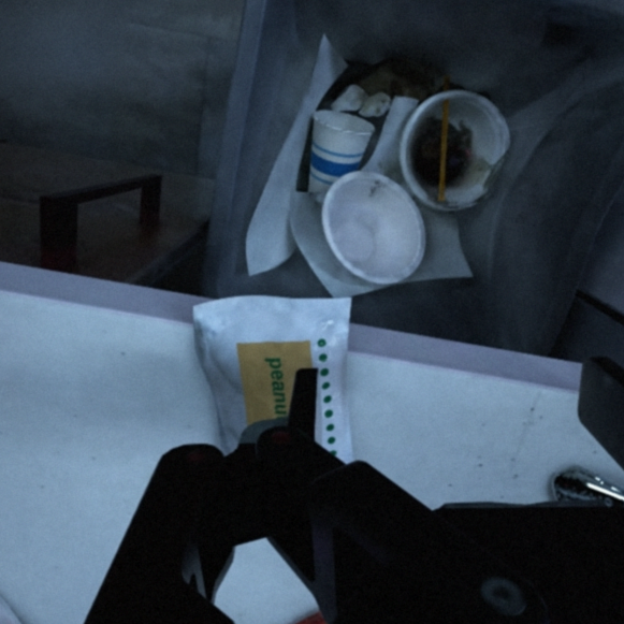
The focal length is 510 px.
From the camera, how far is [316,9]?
1.918 feet

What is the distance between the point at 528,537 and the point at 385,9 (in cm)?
59.2

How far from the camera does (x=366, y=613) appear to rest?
0.074m

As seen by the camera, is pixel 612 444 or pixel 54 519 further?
pixel 54 519

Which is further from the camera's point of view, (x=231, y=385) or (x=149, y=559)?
(x=231, y=385)

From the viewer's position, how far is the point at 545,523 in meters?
0.089

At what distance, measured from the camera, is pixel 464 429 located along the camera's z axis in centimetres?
23.7

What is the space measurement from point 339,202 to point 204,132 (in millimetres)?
467

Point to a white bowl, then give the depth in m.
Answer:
(377, 244), 0.726 m

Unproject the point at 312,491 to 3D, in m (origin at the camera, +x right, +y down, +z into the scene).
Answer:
(0.000, 0.033, 0.095)

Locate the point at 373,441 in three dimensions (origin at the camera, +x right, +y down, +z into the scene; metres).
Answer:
(0.029, 0.061, 0.240)

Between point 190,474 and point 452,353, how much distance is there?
16.9cm

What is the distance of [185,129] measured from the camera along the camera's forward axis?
1014 mm

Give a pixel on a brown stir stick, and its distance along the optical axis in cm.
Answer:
(443, 148), 67.0 cm

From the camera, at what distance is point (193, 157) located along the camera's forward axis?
1031 mm

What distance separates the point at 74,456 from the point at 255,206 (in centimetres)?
42.5

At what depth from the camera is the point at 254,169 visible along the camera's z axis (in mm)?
566

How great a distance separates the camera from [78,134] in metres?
1.021

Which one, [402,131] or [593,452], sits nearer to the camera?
[593,452]
